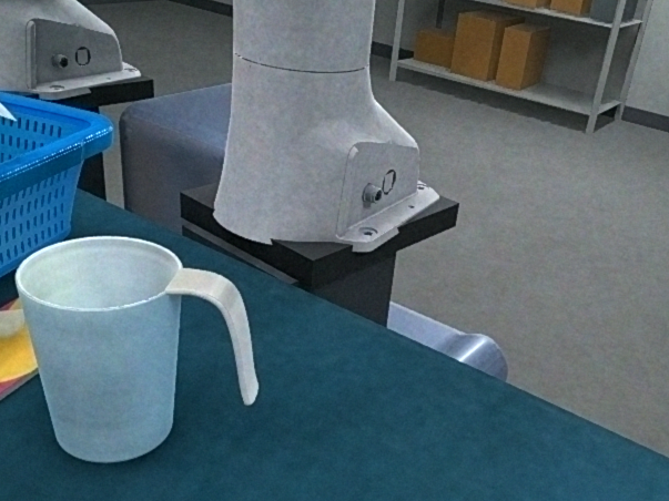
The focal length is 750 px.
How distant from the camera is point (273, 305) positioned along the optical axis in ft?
1.883

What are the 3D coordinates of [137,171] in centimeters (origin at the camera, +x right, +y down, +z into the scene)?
(-23.2, -9.2, 91.5)

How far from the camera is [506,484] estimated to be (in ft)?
1.355

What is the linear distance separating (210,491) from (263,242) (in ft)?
0.882

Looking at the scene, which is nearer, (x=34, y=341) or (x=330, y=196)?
(x=34, y=341)

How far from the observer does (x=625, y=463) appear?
436 millimetres

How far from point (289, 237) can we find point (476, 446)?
0.255 m

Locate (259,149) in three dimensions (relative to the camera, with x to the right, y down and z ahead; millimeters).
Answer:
(-59, -80, 612)

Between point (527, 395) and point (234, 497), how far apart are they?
0.212 meters

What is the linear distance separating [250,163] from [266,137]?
0.091 ft

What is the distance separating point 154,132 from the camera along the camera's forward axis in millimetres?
876

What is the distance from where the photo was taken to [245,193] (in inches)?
24.75

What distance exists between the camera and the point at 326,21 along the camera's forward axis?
567 millimetres

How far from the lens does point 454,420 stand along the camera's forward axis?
18.22 inches

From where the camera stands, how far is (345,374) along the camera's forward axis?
50.0 centimetres

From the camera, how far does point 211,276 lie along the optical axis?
0.390 metres

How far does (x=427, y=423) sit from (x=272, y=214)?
240mm

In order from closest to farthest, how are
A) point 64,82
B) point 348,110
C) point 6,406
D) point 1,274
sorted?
point 6,406, point 1,274, point 348,110, point 64,82

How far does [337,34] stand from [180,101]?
15.73 inches

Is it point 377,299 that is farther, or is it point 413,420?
point 377,299

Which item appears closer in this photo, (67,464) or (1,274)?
(67,464)

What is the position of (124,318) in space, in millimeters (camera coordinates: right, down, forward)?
(-99, 33, 363)

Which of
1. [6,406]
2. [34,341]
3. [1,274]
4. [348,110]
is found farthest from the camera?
[348,110]
